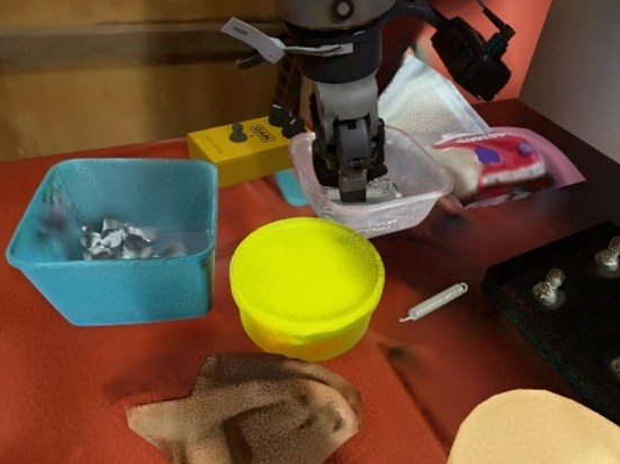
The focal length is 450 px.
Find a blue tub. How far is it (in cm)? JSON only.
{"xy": [179, 208], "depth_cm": 34.2}
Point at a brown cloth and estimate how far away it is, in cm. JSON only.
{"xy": [300, 419], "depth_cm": 23.1}
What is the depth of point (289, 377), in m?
0.250
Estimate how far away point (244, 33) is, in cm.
24.4
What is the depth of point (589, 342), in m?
0.284
